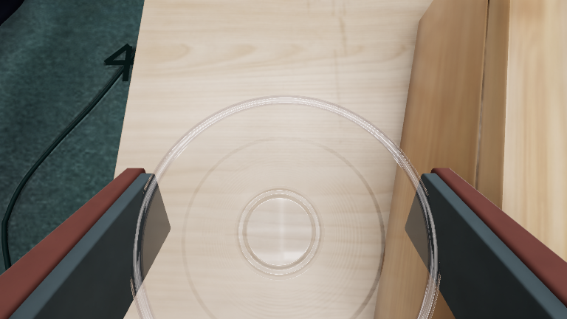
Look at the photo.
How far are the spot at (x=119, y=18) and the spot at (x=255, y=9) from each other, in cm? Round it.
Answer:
Around 111 cm.
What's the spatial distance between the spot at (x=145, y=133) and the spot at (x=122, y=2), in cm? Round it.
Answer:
Around 119 cm.
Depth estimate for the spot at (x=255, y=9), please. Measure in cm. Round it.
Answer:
Around 20 cm.
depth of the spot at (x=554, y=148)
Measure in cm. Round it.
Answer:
Around 8 cm.
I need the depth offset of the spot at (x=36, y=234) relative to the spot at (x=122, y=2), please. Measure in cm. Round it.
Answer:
Around -23 cm.
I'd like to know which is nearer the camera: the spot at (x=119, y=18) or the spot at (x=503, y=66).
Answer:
The spot at (x=503, y=66).
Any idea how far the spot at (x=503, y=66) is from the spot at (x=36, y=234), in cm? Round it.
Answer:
Around 114 cm.
